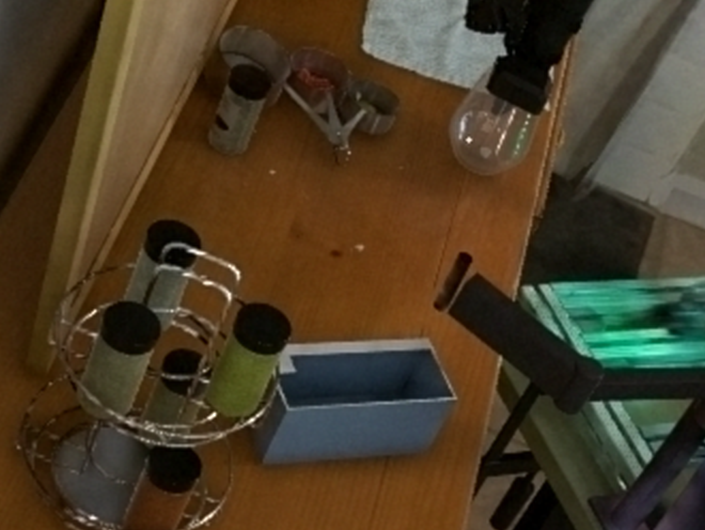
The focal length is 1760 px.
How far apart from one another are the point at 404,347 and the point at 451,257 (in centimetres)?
25.6

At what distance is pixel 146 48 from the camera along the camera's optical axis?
142.3 centimetres

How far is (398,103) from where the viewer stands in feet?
6.324

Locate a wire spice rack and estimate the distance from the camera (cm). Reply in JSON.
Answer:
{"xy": [101, 503], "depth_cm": 142.8}

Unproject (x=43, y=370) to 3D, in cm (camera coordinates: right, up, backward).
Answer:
(-26.6, -9.1, -150.4)

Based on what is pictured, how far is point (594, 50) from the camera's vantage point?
10.733 feet

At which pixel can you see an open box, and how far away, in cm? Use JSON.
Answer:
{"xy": [323, 381], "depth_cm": 158.5}

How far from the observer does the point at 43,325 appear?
4.825ft

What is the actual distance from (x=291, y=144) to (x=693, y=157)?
5.869 ft

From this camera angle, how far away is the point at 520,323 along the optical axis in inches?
60.81

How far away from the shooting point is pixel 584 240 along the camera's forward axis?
340.3 centimetres

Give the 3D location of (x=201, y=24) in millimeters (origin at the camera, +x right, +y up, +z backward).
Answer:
(-150, 238, -1761)

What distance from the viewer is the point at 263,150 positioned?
1.835 m

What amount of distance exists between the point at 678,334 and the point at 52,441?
0.788m

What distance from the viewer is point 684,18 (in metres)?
3.187
